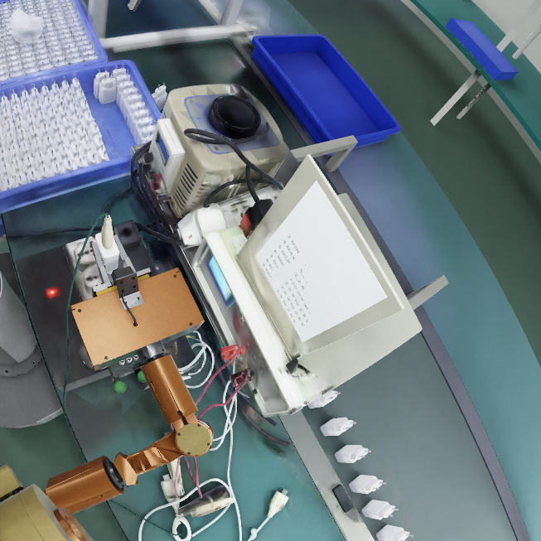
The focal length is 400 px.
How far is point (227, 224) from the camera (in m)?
0.701
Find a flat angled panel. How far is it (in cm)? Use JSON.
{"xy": [331, 291], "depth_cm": 42.6}
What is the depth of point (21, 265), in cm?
65.2
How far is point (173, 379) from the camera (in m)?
0.471
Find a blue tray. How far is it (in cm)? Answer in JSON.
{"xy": [301, 78], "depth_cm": 127.0}
